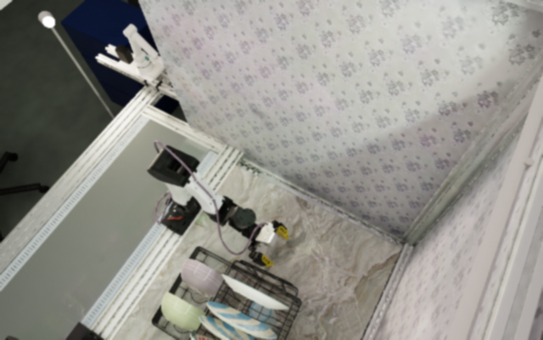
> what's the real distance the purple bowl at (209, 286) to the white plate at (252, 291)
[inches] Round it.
approx. 12 in
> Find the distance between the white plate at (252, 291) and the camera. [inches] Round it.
approx. 38 in
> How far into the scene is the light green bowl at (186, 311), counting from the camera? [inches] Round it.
approx. 46 in
